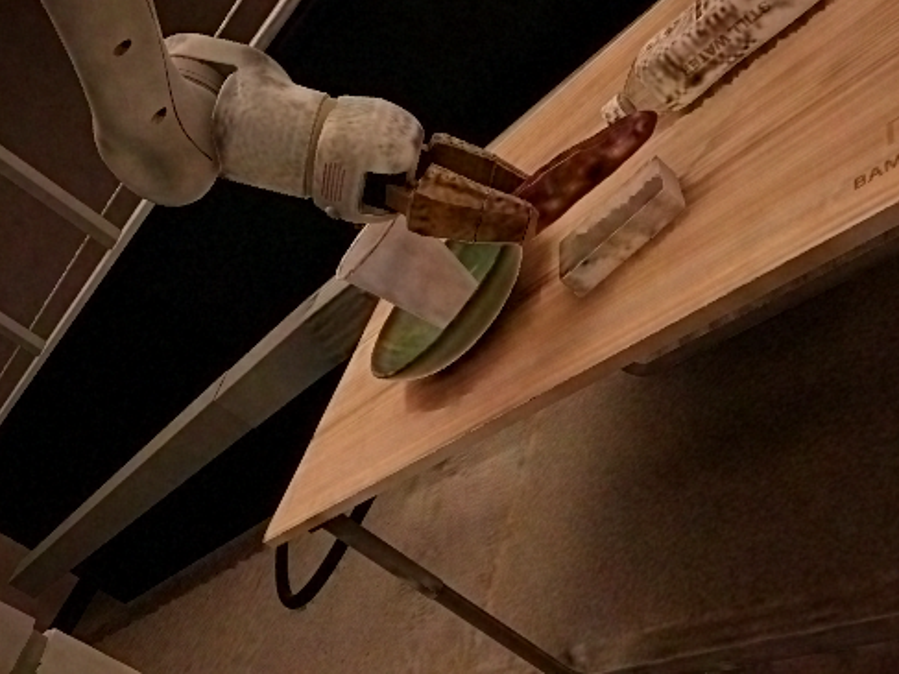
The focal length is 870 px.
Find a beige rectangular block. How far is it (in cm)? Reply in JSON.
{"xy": [586, 252], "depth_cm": 66.1}
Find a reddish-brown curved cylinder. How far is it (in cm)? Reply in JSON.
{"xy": [543, 189], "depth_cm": 63.7}
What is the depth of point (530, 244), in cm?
85.0
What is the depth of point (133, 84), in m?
0.56
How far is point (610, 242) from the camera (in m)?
0.65
